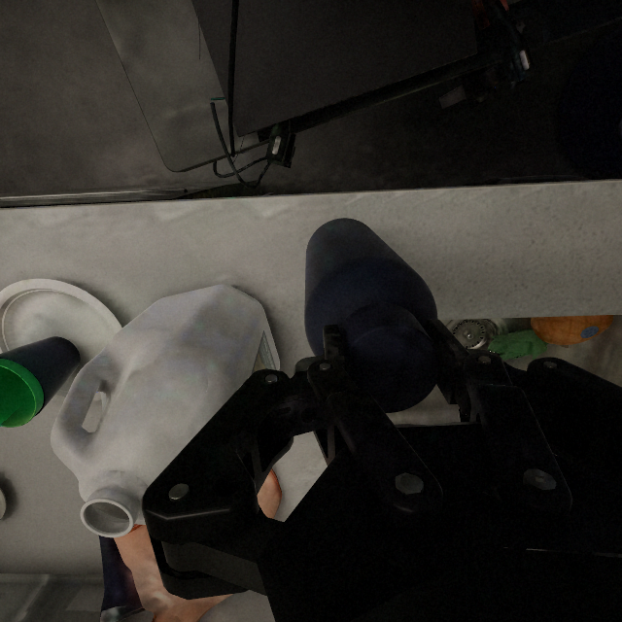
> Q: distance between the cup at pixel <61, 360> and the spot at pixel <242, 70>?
About 385 millimeters
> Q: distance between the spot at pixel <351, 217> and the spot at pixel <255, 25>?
About 215 millimeters
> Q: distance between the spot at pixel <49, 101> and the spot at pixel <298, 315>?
About 1270 millimeters
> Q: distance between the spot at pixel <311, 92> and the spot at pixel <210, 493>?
About 416 millimeters
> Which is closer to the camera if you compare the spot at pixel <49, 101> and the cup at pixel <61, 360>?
The cup at pixel <61, 360>
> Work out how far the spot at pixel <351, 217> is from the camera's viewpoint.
About 397 millimeters
